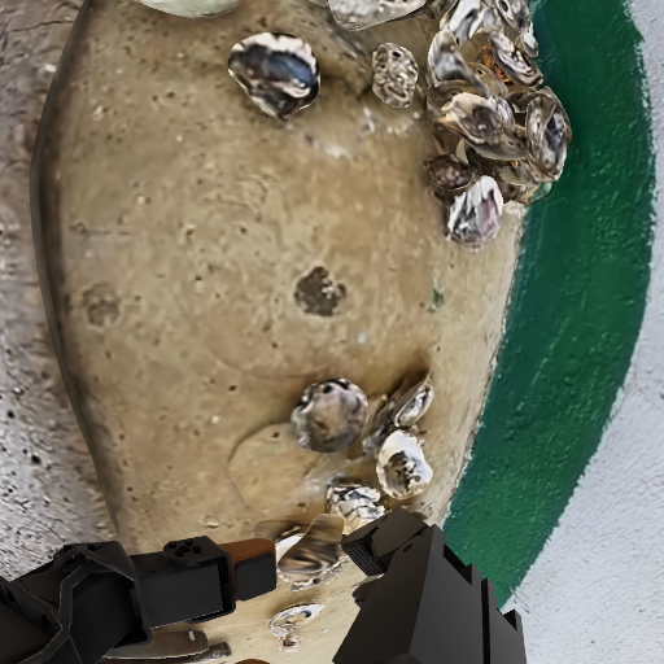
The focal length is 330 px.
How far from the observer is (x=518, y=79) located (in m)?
0.167

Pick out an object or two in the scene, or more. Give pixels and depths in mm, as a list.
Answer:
- grey shell (296, 559): 130 mm
- oyster shell (330, 423): 185 mm
- speckled shell (392, 79): 141 mm

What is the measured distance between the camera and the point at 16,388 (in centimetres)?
9.3

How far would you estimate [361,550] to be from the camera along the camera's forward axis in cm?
12.8

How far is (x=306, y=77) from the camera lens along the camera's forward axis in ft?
0.402

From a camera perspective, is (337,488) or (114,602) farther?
(337,488)

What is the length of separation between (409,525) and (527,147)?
0.222 m

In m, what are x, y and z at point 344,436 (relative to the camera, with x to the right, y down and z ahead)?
(0.007, 0.061, 0.190)

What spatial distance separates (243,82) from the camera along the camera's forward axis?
11.3cm

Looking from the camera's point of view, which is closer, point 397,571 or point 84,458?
point 397,571

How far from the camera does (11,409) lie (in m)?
0.092

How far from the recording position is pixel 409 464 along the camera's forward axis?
0.727 ft

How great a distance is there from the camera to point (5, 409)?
0.090 meters

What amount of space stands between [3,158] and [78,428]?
0.118m

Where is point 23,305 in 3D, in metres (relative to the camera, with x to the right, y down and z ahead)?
(-0.119, -0.010, 0.090)

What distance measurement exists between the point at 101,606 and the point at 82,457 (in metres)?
0.070

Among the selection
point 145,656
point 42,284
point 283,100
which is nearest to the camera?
point 42,284

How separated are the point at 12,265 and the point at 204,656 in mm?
347
